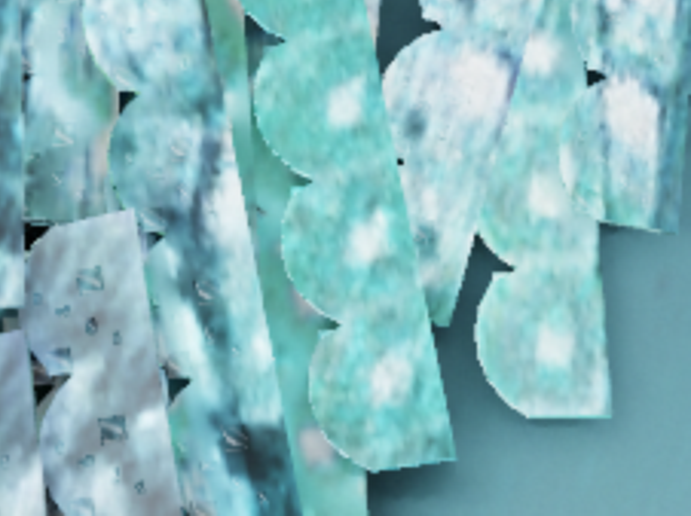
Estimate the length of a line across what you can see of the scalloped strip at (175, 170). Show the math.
Physical span ≈ 2.3 cm
Edge pixels: (110, 183), (234, 159)
Span in pixels = √((234 - 110)² + (183 - 159)²) = 126 px
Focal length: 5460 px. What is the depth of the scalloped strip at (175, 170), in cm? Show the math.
Depth = focal length · physical span / span in pixels = 5460 · 2.3 / 126 = 99.7 cm
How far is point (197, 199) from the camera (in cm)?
93.9
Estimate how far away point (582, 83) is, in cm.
96.1
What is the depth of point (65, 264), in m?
0.928
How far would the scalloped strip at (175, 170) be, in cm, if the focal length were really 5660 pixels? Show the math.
Depth = focal length · physical span / span in pixels = 5660 · 2.3 / 126 = 103.3 cm
